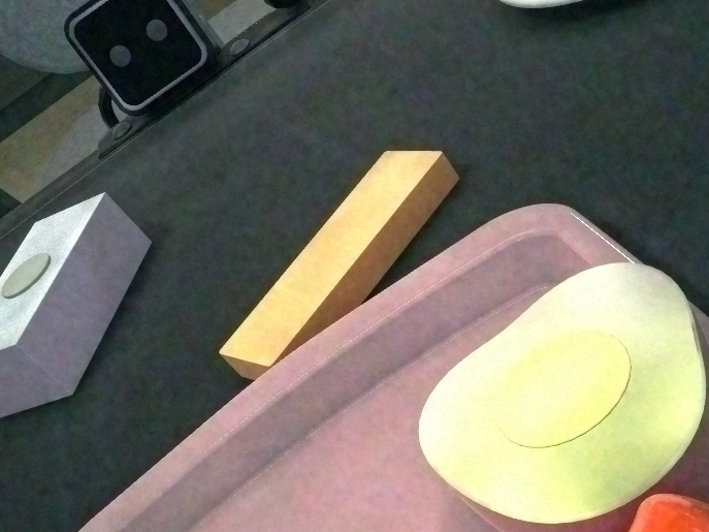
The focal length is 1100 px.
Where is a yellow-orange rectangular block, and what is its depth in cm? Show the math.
Location: (307, 301)
Edge pixels: (248, 377), (437, 150)
Span in pixels = sqrt((437 - 248)**2 + (377 - 150)**2) = 295 px
Actual span ~ 7.8 cm
Distance = focal length * actual span / span in pixels = 1100 * 7.8 / 295 = 29.1 cm
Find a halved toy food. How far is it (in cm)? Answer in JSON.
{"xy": [557, 473], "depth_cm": 15.8}
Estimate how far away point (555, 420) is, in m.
0.165
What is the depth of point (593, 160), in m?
0.269
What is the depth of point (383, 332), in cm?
24.7
